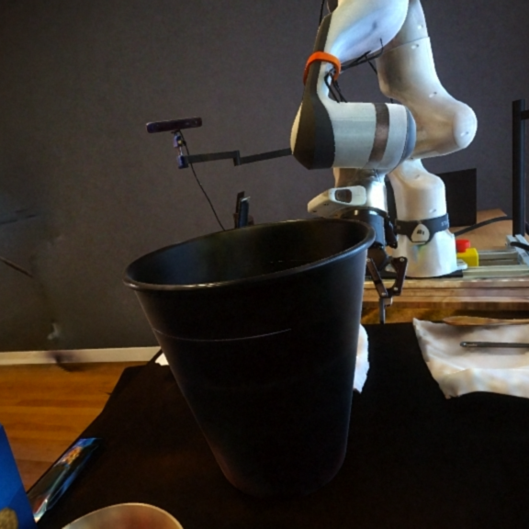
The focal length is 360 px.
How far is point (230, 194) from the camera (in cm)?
200.5
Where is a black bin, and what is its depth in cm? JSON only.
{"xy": [237, 292], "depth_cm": 28.3}
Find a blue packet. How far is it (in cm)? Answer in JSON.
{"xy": [55, 489], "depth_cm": 44.4}
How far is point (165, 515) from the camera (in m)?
0.331
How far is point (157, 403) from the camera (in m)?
0.616
